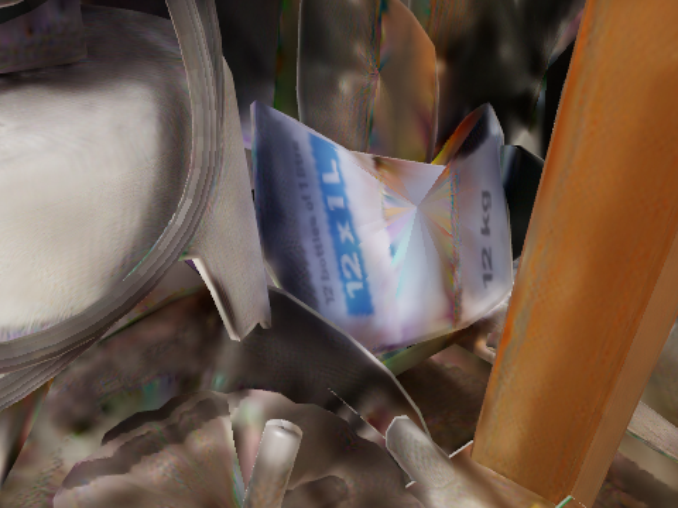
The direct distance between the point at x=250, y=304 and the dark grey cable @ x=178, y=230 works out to 12.1 centimetres.
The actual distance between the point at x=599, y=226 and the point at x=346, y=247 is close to 22.6 centimetres.
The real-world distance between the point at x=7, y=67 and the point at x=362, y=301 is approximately 27.1 centimetres.
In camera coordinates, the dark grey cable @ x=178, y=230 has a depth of 20.6 centimetres.
